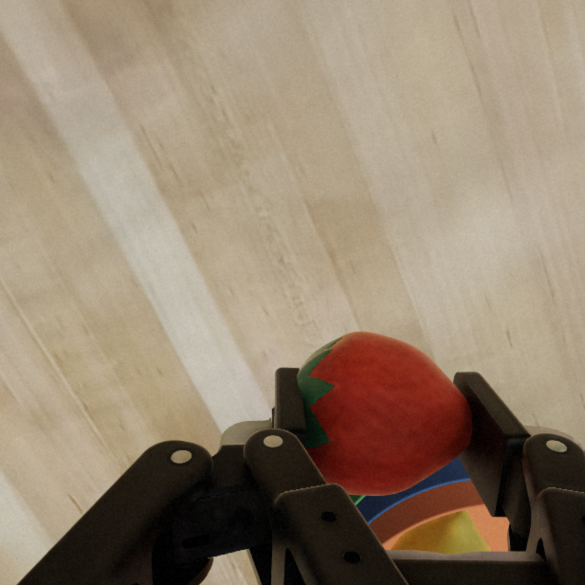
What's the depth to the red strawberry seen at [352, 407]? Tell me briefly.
Approximately 13.3 cm.
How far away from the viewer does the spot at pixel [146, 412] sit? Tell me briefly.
26.1 cm or so.
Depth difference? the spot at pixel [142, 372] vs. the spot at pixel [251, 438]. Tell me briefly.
by 13.9 cm
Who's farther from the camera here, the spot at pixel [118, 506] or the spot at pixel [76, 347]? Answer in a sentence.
My answer is the spot at pixel [76, 347].
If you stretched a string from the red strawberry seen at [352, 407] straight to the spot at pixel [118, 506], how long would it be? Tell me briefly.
Estimated: 5.9 cm.
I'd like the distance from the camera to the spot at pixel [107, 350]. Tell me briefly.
Looks like 25.1 cm.
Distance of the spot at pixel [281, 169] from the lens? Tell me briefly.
Close to 23.0 cm.
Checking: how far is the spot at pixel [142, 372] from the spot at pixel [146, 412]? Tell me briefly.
Just about 2.1 cm.
